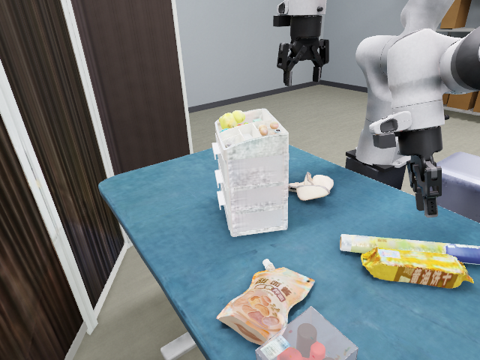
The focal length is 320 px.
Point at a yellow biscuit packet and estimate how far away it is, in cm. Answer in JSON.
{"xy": [451, 274], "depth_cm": 58.2}
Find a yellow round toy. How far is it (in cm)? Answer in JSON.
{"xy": [235, 116], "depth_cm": 79.7}
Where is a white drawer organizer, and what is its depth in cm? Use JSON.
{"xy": [265, 189], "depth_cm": 72.2}
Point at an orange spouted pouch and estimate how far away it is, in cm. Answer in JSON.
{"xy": [247, 310], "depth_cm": 53.0}
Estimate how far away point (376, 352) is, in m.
0.50
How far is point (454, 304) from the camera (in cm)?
57.0
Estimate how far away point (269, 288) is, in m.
0.57
